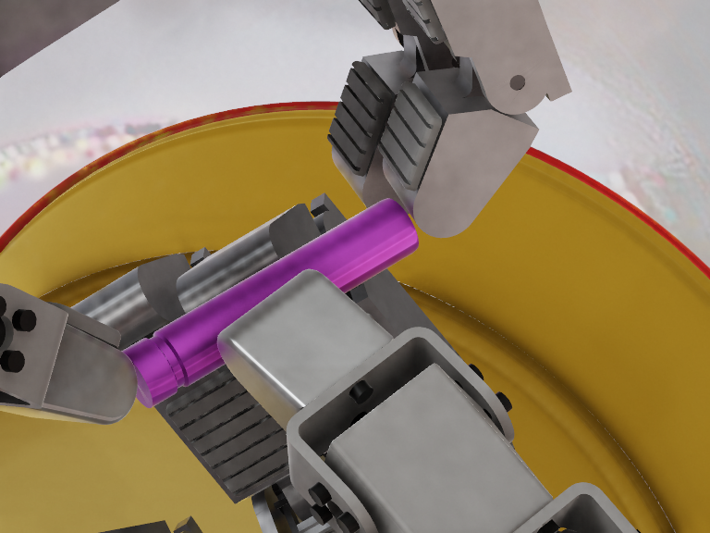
- sensor-to-surface at x=557, y=42 distance: 0.911 m
- camera proximity the surface at x=386, y=241 vs the surface at x=44, y=526: the surface at x=386, y=241
- lens-to-surface at x=489, y=509 distance: 0.454 m
